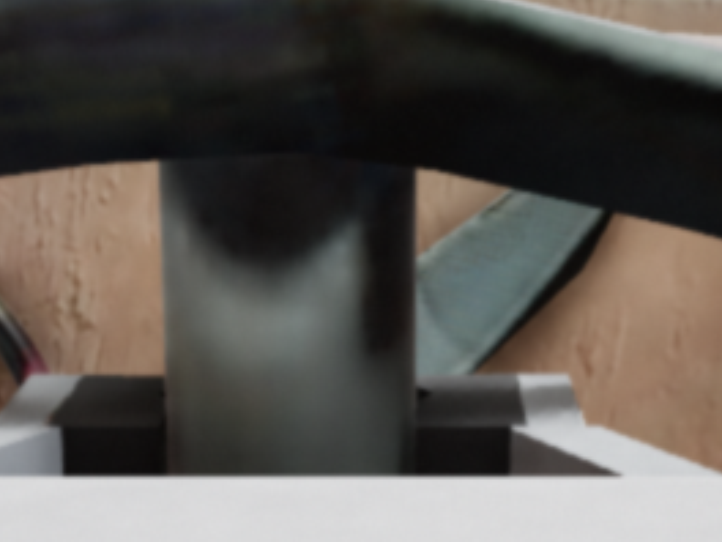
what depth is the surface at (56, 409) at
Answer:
13.0 centimetres.
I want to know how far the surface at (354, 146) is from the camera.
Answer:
11.5 centimetres.
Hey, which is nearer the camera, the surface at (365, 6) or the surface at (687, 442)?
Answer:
The surface at (365, 6).
